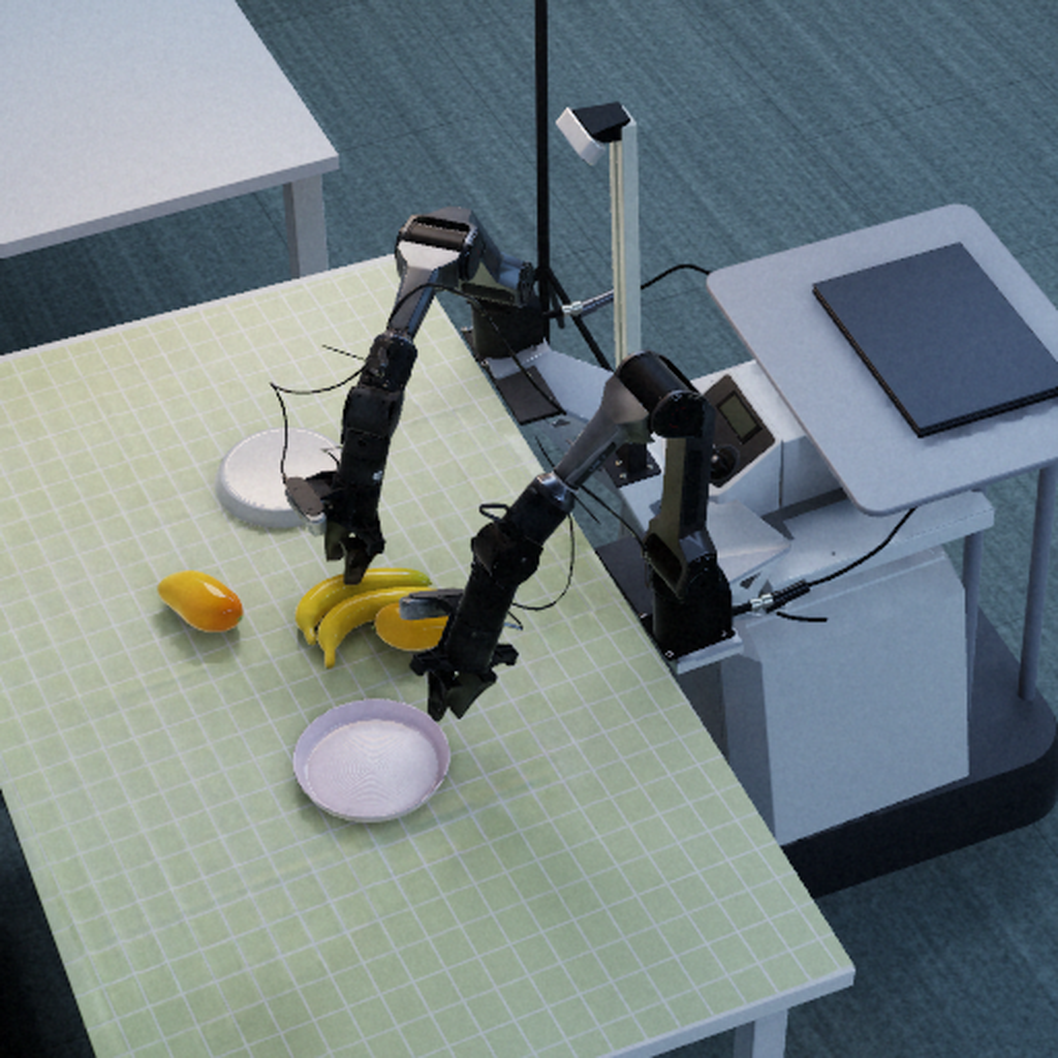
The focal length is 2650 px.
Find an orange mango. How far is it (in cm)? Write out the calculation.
Location: (201, 612)
Edges: (184, 619), (218, 580)
Size in pixels = √((218 - 184)² + (619 - 580)²) = 52 px
Real size ≈ 6.4 cm
Distance from the camera = focal length · real size / size in pixels = 2650 · 6.4 / 52 = 326.2 cm
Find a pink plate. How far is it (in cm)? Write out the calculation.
Location: (366, 747)
Edges: (293, 760), (449, 760)
Size in pixels = 449 - 293 = 156 px
Real size ≈ 18.5 cm
Distance from the camera = focal length · real size / size in pixels = 2650 · 18.5 / 156 = 314.3 cm
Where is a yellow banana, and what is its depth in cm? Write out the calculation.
Location: (313, 600)
Edges: (296, 623), (406, 568)
Size in pixels = √((406 - 296)² + (623 - 568)²) = 123 px
Real size ≈ 15.8 cm
Distance from the camera = focal length · real size / size in pixels = 2650 · 15.8 / 123 = 340.4 cm
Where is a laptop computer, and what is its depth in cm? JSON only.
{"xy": [943, 315], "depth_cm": 359.9}
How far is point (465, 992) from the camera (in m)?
2.897
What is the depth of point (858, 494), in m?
3.388
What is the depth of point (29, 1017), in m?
3.795
